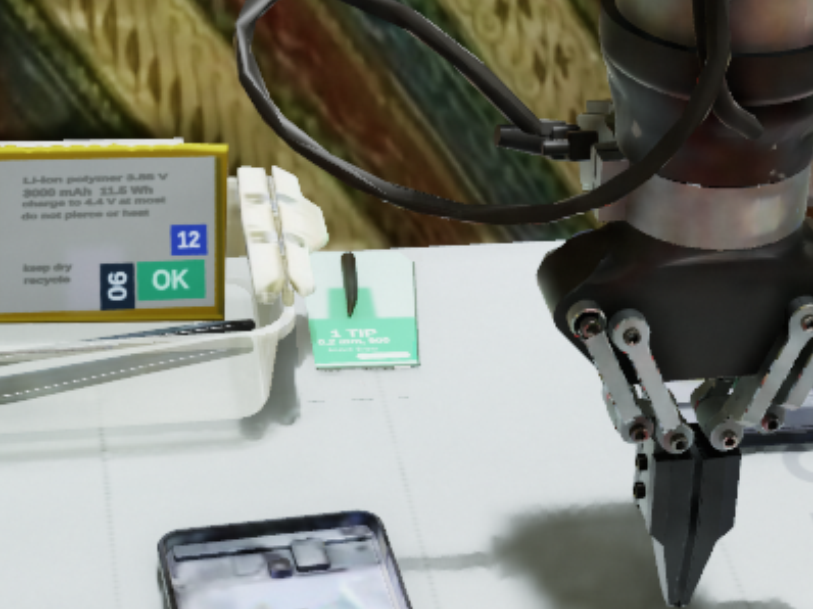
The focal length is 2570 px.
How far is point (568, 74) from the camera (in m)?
0.970
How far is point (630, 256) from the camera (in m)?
0.712
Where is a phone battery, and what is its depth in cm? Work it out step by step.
Position in the image: (152, 221)
Endpoints: (104, 143), (106, 322)
Apparent size = √((106 - 104)² + (322 - 143)²) = 179 px
True size ≈ 6.6 cm
Depth = focal length × true size / apparent size = 2570 × 6.6 / 179 = 94.8 cm
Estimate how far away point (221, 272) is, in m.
0.935
